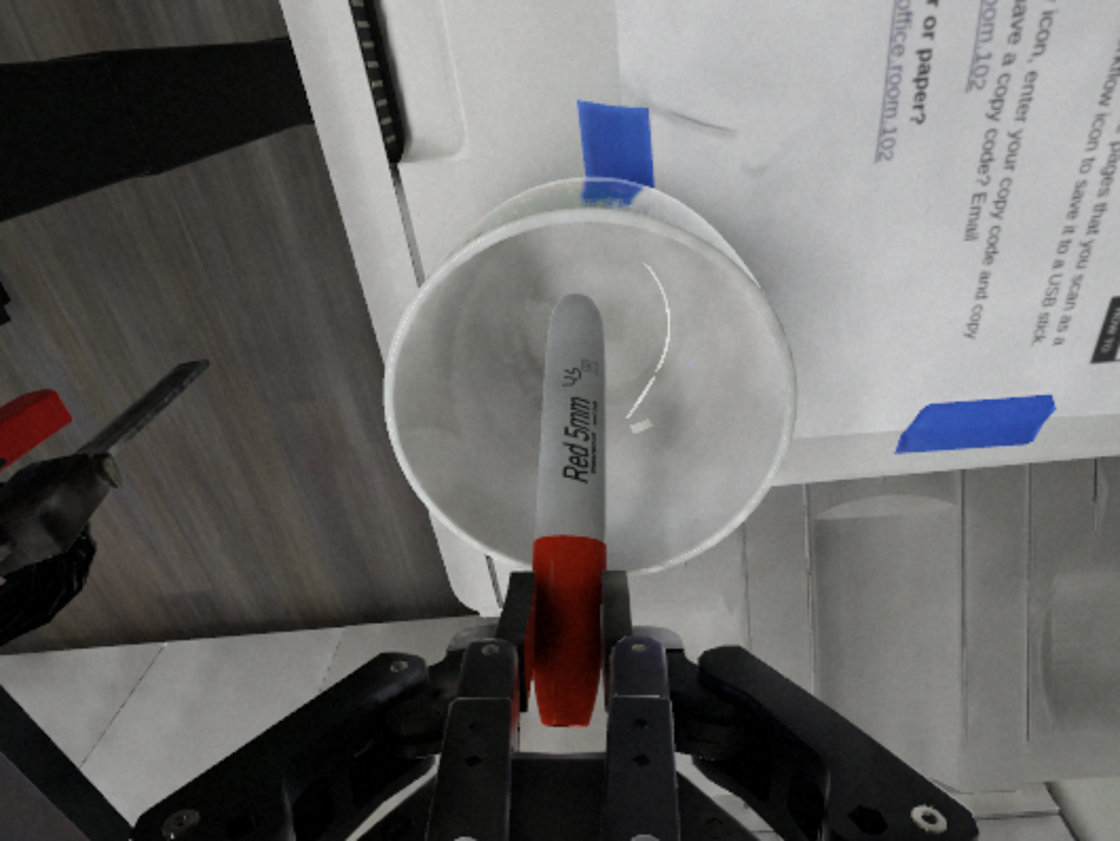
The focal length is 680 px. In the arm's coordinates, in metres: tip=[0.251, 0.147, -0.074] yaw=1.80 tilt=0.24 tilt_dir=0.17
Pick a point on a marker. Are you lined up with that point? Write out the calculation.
Marker: pixel (573, 482)
Spot straight below the gripper: (569, 582)
Offset right in the image ≈ 0.001 m
Offset up in the image ≈ 0.026 m
Image right, in the arm's axes = (cos(yaw), sin(yaw)) = (cos(1.80), sin(1.80)) = (-0.227, 0.974)
Image up, in the arm's axes = (-sin(yaw), cos(yaw)) = (-0.974, -0.227)
Move = offset right · image right + offset up · image up = 0.001 · (-0.227, 0.974) + 0.026 · (-0.974, -0.227) = (-0.026, -0.005) m
Goal = tip + move = (0.251, 0.147) + (-0.026, -0.005) = (0.225, 0.142) m
Length of the move = √((-0.026)² + (-0.005)²) = 0.026 m
Lined up (within 0.02 m)? 0.026 ≥ 0.02, so no
